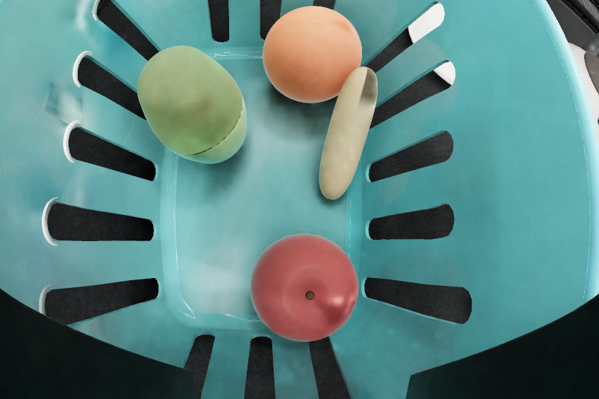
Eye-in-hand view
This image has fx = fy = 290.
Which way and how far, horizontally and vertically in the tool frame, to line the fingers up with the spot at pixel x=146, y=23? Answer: 8.4 centimeters left / 14.9 centimeters up
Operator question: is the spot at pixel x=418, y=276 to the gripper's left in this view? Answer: no
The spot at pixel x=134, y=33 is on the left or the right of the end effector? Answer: left
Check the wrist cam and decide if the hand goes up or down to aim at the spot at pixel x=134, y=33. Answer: up
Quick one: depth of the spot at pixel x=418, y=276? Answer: 12.0 centimeters
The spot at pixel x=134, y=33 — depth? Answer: 14.8 centimeters
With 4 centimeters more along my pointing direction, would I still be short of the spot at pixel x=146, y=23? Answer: yes
